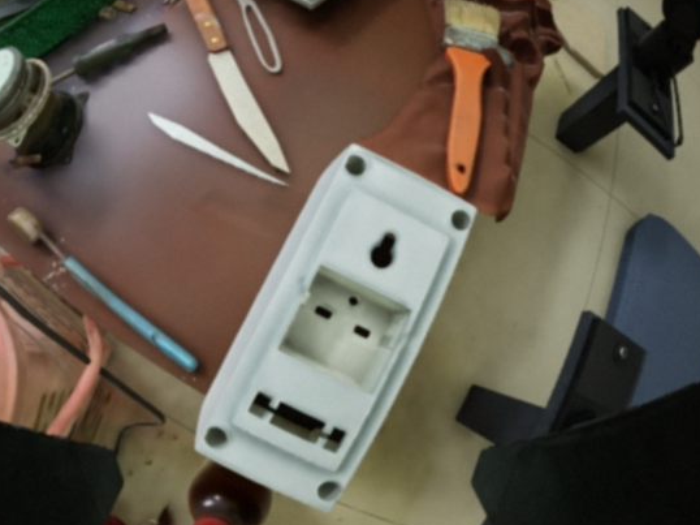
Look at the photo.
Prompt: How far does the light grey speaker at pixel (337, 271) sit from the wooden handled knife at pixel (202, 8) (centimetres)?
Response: 29.3 cm

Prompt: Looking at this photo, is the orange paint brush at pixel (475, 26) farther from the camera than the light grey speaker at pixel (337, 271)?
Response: yes

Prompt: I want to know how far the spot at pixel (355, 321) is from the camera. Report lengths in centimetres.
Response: 17.8 cm

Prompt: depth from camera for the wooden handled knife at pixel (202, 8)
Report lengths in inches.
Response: 10.9 in

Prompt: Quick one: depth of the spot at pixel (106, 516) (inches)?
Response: 2.3 in

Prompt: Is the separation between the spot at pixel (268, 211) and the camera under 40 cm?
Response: yes

